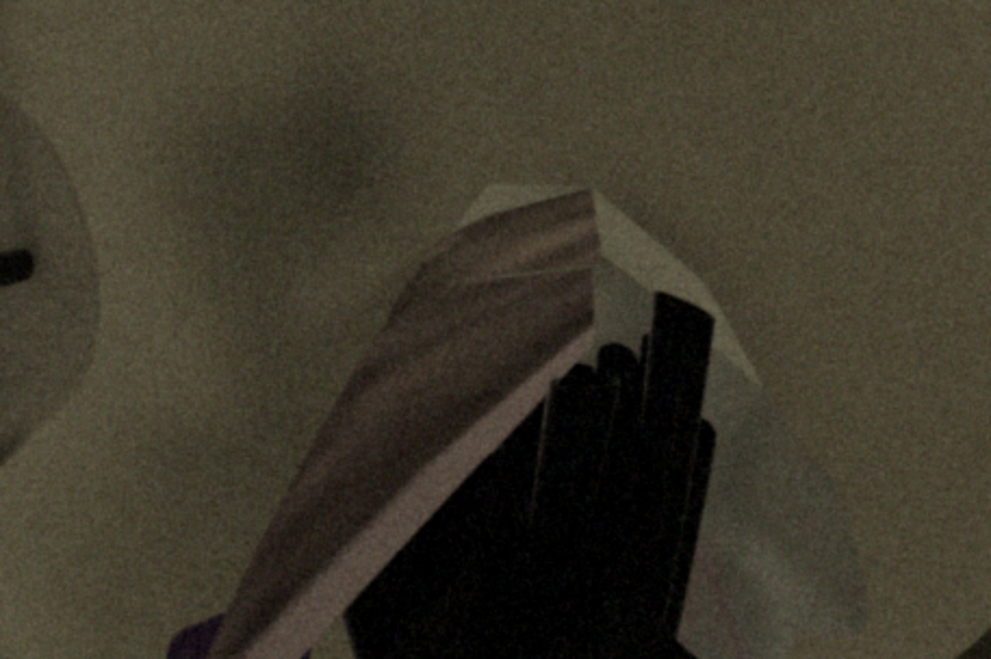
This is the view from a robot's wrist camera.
Q1. Pixel (627, 304): lateral and vertical shift needed to align the TCP (centimeters)? Just the number. Count left and up as positive.
A1. (-1.7, 3.4)

Q2. Project the fingertip-to-pixel (627, 304) vector onto the approach axis: how long is it (centimeters)? Just the number.
A2. 4.5

